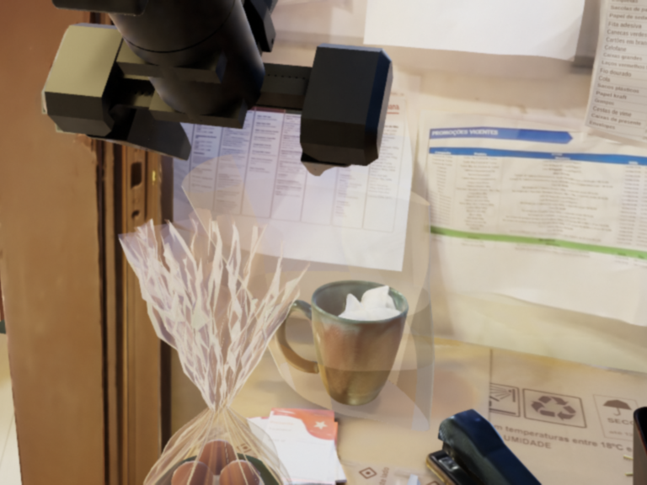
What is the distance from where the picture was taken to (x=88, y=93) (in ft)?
1.227

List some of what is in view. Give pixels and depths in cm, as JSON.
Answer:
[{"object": "clear cellophane wrapped gift", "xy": [216, 308], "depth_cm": 34.3}]

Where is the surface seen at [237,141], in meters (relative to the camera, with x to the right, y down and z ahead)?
(-0.098, -0.115, 0.800)

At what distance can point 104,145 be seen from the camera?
68.9cm

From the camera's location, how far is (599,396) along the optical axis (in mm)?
730

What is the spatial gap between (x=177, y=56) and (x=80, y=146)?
41.9 centimetres

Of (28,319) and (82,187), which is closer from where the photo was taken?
(82,187)

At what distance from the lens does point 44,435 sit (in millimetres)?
812

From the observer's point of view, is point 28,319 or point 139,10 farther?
point 28,319

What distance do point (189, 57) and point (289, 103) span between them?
74 millimetres

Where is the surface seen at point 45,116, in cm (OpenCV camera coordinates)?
(-27.3, -12.4, 69.3)

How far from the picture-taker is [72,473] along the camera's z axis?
32.11 inches

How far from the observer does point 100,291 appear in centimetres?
73.5

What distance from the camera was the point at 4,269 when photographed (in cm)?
76.0

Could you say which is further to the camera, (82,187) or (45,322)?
(45,322)

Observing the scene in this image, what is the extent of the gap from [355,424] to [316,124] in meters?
0.386

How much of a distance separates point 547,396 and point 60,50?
22.60 inches

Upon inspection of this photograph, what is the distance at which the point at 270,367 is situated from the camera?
753 millimetres
